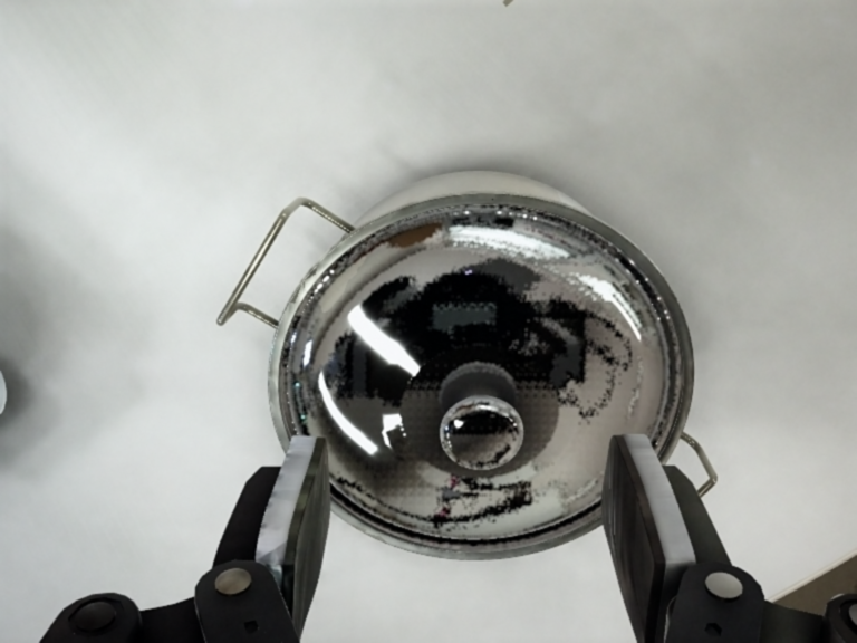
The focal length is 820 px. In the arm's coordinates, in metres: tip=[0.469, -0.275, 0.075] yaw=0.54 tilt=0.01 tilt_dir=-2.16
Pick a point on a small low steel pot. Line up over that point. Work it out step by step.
Small low steel pot: at (472, 185)
Where the gripper would land: (463, 443)
Offset right in the image ≈ 0.002 m
Offset up in the image ≈ 0.043 m
Image right, in the arm's axes = (cos(yaw), sin(yaw)) = (cos(0.54), sin(0.54)) = (0.858, 0.514)
Image up, in the arm's axes = (-sin(yaw), cos(yaw)) = (-0.514, 0.858)
Move = offset right × image right + offset up × image up = 0.002 × (0.858, 0.514) + 0.043 × (-0.514, 0.858) = (-0.020, 0.038) m
New position = tip + move = (0.469, -0.275) + (-0.020, 0.038) = (0.449, -0.237) m
Length of the move = √((-0.020)² + 0.038²) = 0.043 m
Lined up to begin with (within 0.02 m)? 0.043 ≥ 0.02, so no
